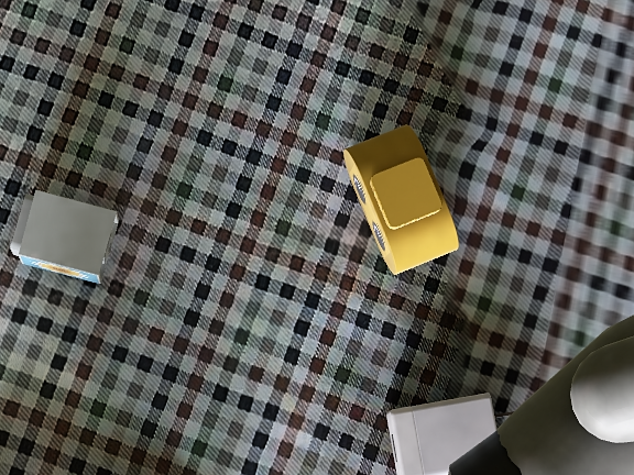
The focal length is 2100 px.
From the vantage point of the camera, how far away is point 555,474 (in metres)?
0.655

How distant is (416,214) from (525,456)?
322 mm

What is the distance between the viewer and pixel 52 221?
0.973 metres

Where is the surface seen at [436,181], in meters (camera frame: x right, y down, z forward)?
(0.056, -0.026, 0.982)

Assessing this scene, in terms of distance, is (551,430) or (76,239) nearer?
(551,430)

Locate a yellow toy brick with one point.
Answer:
(406,203)

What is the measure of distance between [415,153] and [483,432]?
0.442 feet

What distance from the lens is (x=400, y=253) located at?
980 mm

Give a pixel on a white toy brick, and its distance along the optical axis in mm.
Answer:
(80,227), 973 mm

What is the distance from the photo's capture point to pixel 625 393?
2.098ft

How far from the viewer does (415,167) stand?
0.977 meters

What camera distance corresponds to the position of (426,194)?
3.202ft

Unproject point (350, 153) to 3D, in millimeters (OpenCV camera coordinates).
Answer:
(16, -40, 987)

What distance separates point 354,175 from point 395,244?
42 millimetres

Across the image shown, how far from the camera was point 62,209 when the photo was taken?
3.195ft

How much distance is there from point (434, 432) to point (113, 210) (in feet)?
0.596

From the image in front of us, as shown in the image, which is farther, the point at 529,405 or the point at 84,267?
the point at 84,267

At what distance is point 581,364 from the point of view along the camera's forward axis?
0.656 metres

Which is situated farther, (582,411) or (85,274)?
(85,274)
